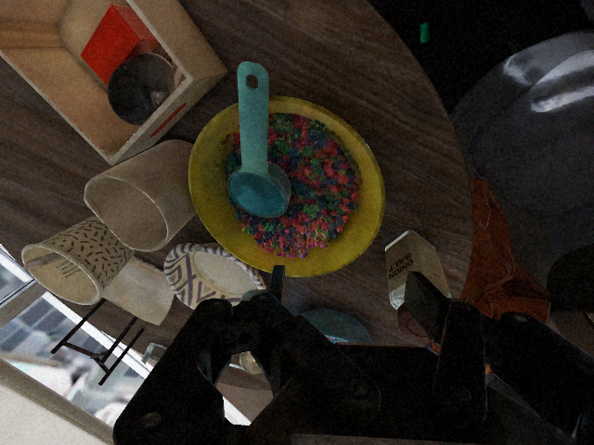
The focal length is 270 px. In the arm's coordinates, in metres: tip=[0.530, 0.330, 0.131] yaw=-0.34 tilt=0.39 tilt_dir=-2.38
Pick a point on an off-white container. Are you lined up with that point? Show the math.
Off-white container: at (136, 207)
Going straight down, the gripper lands at: (350, 193)
Gap right in the picture ≈ -0.220 m
Gap up in the picture ≈ -0.034 m
Picture right, in the arm's axes = (cos(yaw), sin(yaw)) = (cos(-0.34), sin(-0.34)) = (0.943, -0.333)
Picture up, in the arm's axes = (-sin(yaw), cos(yaw)) = (0.333, 0.943)
Move = gap right × picture right + gap up × picture up = -0.220 × (0.943, -0.333) + (-0.034) × (0.333, 0.943) = (-0.219, 0.041) m
New position = tip + move = (0.530, 0.330) + (-0.219, 0.041) = (0.311, 0.371) m
Distance to move = √((-0.219)² + 0.041²) = 0.223 m
Lined up (within 0.02 m)? 0.223 ≥ 0.02, so no
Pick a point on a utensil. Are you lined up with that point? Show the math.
Utensil: at (252, 109)
Going straight down, the gripper lands at: (350, 193)
Gap right in the picture ≈ -0.079 m
Gap up in the picture ≈ 0.078 m
Picture right, in the arm's axes = (cos(yaw), sin(yaw)) = (cos(-0.34), sin(-0.34)) = (0.943, -0.333)
Picture up, in the arm's axes = (-sin(yaw), cos(yaw)) = (0.333, 0.943)
Move = gap right × picture right + gap up × picture up = -0.079 × (0.943, -0.333) + 0.078 × (0.333, 0.943) = (-0.049, 0.100) m
New position = tip + move = (0.530, 0.330) + (-0.049, 0.100) = (0.481, 0.430) m
Distance to move = √((-0.049)² + 0.100²) = 0.111 m
Lined up (within 0.02 m)? 0.111 ≥ 0.02, so no
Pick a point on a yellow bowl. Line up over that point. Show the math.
Yellow bowl: at (210, 180)
Going straight down, the gripper lands at: (350, 193)
Gap right in the picture ≈ -0.135 m
Gap up in the picture ≈ 0.004 m
Picture right, in the arm's axes = (cos(yaw), sin(yaw)) = (cos(-0.34), sin(-0.34)) = (0.943, -0.333)
Picture up, in the arm's axes = (-sin(yaw), cos(yaw)) = (0.333, 0.943)
Move = gap right × picture right + gap up × picture up = -0.135 × (0.943, -0.333) + 0.004 × (0.333, 0.943) = (-0.126, 0.049) m
New position = tip + move = (0.530, 0.330) + (-0.126, 0.049) = (0.404, 0.379) m
Distance to move = √((-0.126)² + 0.049²) = 0.135 m
Lined up before moving (within 0.02 m)? 0.135 ≥ 0.02, so no
